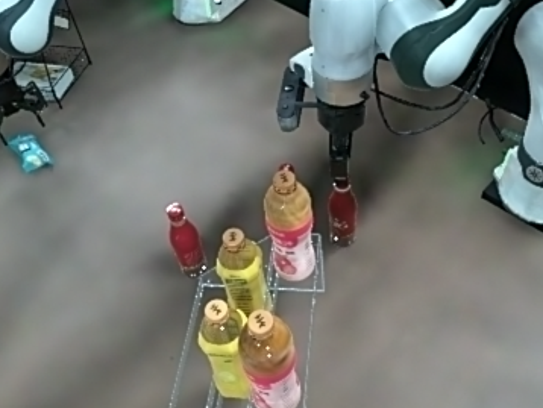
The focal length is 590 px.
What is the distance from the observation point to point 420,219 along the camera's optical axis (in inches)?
45.94

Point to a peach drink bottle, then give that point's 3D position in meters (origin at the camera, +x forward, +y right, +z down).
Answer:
(261, 367), at (0.677, -0.009, 0.182)

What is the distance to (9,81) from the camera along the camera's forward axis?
1209mm

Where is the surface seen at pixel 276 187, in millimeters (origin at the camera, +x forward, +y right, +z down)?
(784, 9, -23)

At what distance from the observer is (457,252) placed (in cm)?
111.0

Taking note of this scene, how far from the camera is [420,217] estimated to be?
1.169 metres

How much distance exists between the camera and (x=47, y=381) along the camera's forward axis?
1039mm

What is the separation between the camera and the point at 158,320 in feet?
3.569

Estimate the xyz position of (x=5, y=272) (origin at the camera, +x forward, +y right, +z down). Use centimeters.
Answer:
(119.0, -51.4, 13.0)

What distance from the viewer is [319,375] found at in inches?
39.08

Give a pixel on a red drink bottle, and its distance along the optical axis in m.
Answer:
(187, 254), 1.065 m

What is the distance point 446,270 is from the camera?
1.089m
